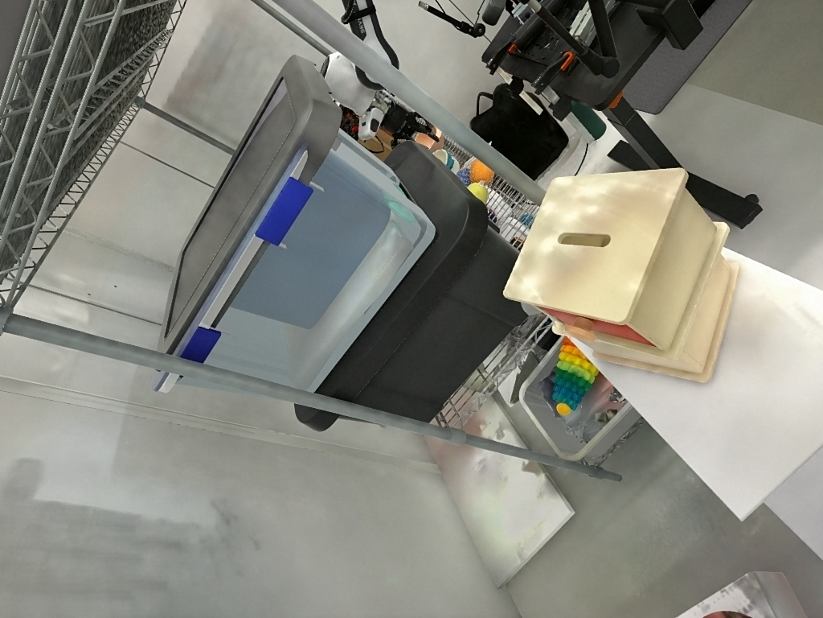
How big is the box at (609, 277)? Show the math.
Physical size ≈ 19.0 cm
Endpoints: (584, 341), (653, 169)
Apparent size = sqrt((653 - 584)^2 + (341 - 169)^2) = 185 px
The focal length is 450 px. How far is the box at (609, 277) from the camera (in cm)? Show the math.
Depth = focal length * physical size / apparent size = 450 * 19.0 / 185 = 46.2 cm
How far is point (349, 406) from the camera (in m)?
0.842
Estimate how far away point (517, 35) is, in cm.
118.0
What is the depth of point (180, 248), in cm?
195.3
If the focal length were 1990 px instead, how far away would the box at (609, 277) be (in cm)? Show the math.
Depth = focal length * physical size / apparent size = 1990 * 19.0 / 185 = 204.4 cm
